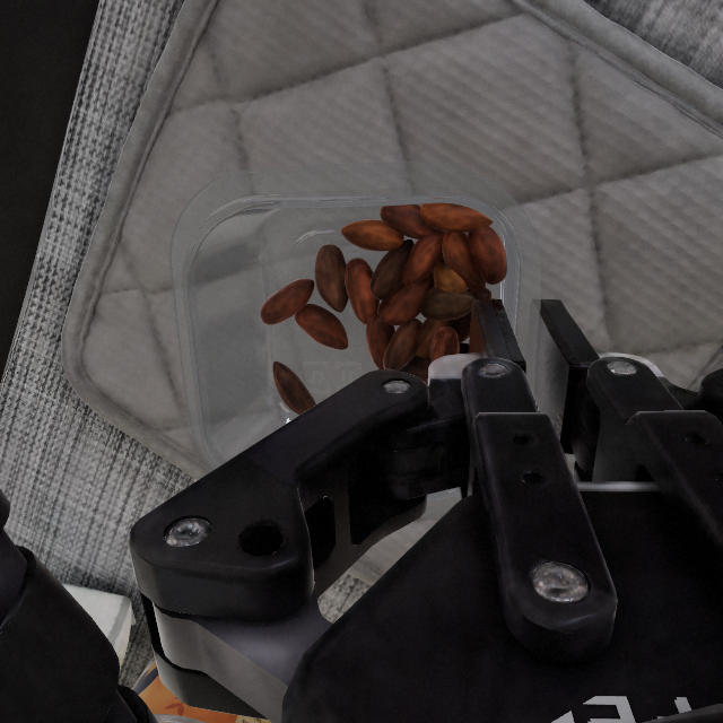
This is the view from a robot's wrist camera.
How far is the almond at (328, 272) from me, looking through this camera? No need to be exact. Approx. 18 cm
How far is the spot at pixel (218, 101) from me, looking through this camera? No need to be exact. Approx. 22 cm
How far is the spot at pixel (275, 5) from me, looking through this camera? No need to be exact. Approx. 20 cm
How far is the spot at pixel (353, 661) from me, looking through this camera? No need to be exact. Approx. 7 cm
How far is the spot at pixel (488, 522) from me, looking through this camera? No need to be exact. Approx. 9 cm
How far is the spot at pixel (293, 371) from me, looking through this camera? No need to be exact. Approx. 20 cm
